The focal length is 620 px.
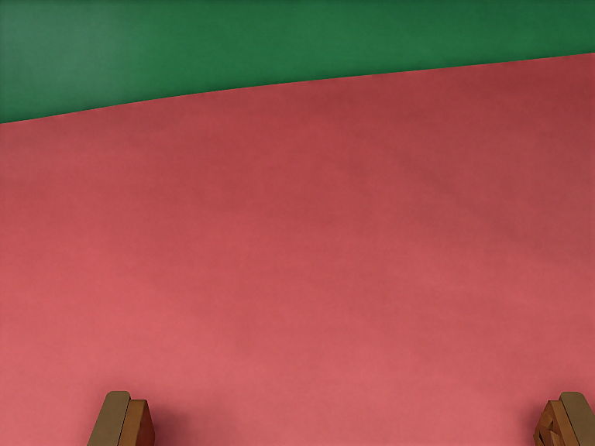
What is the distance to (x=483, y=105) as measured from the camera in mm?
157

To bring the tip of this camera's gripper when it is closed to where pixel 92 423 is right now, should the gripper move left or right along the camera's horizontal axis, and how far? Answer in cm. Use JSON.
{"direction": "left", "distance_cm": 5.0}

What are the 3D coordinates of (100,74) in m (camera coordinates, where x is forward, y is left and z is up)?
(0.168, 0.053, 0.040)

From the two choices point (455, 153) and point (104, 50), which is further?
point (104, 50)

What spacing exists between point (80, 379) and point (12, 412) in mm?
14

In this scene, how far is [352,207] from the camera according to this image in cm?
14.4

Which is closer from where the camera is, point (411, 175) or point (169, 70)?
point (411, 175)

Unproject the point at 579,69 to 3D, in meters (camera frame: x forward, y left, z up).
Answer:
(0.163, -0.074, 0.040)

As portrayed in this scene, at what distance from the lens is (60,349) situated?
130 millimetres

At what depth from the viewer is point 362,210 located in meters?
0.144

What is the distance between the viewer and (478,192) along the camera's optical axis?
0.479 feet

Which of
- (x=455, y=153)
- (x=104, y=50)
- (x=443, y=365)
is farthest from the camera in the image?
(x=104, y=50)

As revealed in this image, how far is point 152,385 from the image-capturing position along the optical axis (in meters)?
0.127

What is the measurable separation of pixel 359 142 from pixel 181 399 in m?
0.073

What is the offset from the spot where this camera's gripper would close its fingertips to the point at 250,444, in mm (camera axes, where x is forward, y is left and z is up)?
(5, 18, -7)

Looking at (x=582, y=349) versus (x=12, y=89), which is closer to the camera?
(x=582, y=349)

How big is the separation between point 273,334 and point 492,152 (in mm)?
69

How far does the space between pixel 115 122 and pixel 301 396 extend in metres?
0.082

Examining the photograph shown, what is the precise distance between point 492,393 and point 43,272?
9.9cm

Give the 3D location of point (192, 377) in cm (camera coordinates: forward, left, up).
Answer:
(12.8, 2.2, -3.2)

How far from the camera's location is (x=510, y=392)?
12.6 cm

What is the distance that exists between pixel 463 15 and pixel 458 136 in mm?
46

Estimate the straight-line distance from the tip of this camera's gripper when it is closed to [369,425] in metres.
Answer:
0.009

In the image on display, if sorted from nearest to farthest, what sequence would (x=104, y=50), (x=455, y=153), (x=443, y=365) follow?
(x=443, y=365)
(x=455, y=153)
(x=104, y=50)

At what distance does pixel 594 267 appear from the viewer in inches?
5.43

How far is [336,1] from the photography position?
7.05 inches
